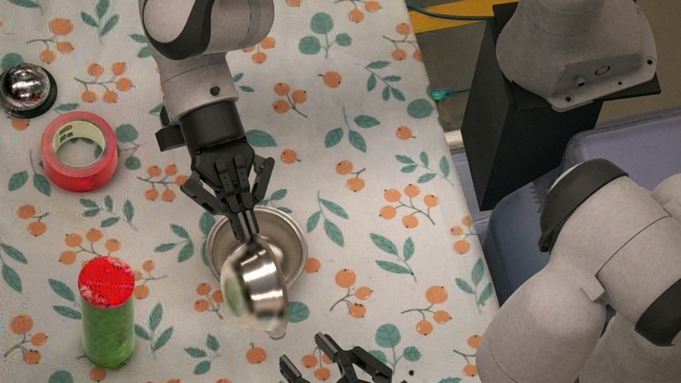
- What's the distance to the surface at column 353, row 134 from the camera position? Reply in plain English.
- 10.8 ft or so.
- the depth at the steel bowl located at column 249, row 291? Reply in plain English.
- The camera is 9.7 ft from the steel bowl located at column 249, row 291.
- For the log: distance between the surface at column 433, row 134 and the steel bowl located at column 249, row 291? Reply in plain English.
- Estimated: 1.5 ft.
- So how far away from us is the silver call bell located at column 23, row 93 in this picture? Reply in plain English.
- Roughly 10.6 ft.
